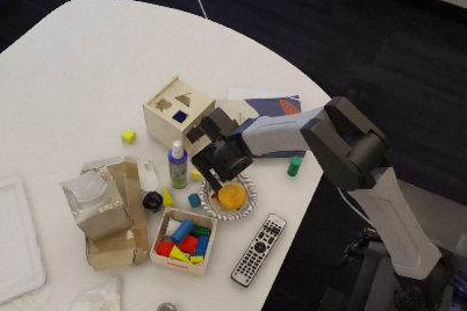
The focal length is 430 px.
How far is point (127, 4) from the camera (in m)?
1.560
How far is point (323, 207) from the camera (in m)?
1.974
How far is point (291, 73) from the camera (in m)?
1.384
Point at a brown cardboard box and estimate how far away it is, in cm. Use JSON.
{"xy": [105, 258], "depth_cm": 103.3}
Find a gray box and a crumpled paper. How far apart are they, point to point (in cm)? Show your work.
Gray box: pixel (113, 218), depth ≈ 99.5 cm
Crumpled paper: pixel (103, 306), depth ≈ 100.7 cm
Difference in the image plane ≈ 20.8 cm
Depth difference = 100.7 - 99.5 = 1.2 cm
Total distance = √(difference in the image plane² + depth difference²) = √(20.8² + 1.2²) = 20.8 cm
